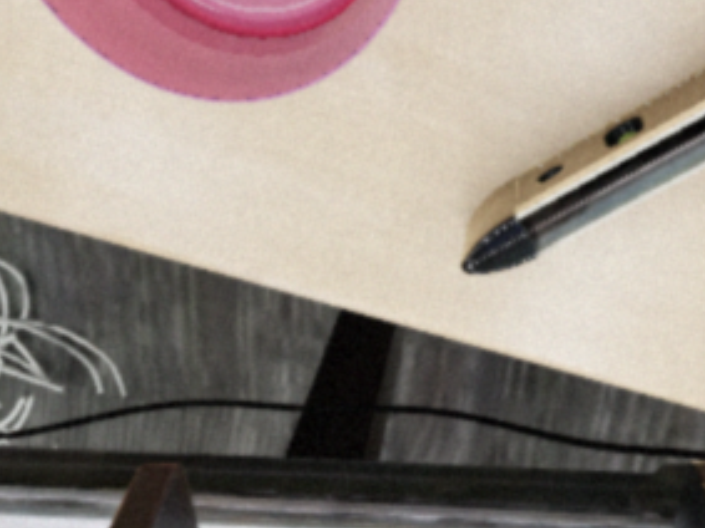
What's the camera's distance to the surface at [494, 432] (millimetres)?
1443 mm.
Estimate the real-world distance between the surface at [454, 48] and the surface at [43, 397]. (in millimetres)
1434 mm.
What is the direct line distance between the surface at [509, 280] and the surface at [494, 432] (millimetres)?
1186 mm.
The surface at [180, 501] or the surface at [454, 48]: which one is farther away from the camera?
The surface at [454, 48].
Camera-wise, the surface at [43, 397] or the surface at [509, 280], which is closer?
The surface at [509, 280].
